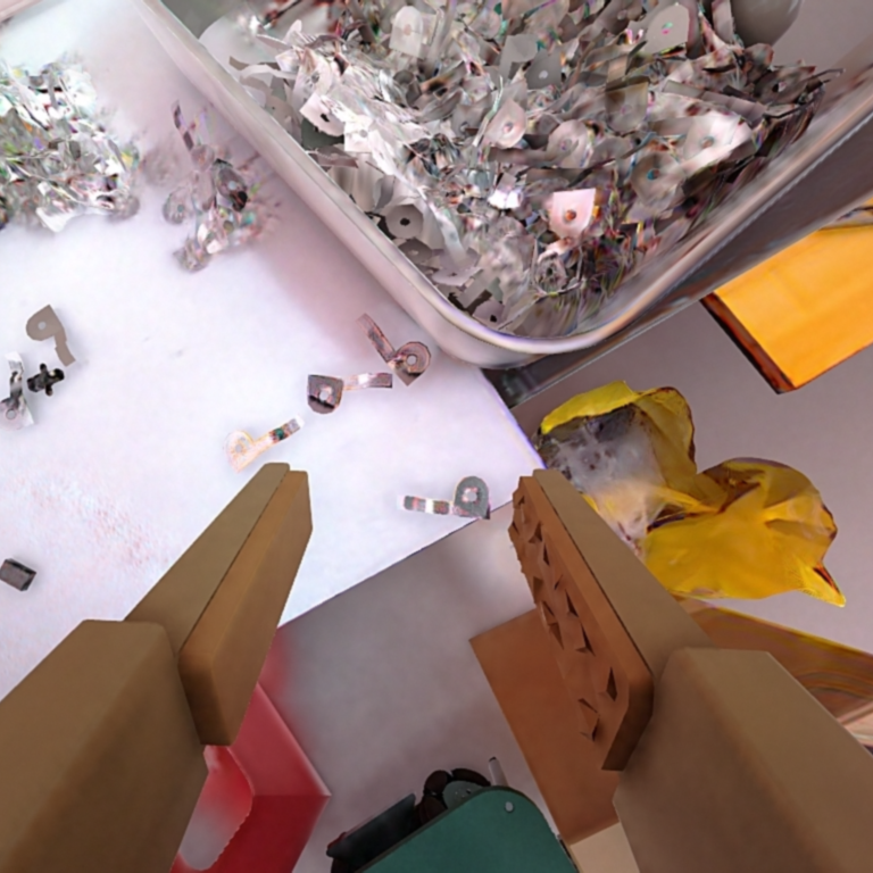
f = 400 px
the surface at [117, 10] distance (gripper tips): 22.7 cm
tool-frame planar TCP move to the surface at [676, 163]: 6.7 cm to the right, 6.1 cm up
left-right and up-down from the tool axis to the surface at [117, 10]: 11.8 cm to the left, 12.8 cm up
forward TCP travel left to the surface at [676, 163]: 6.8 cm
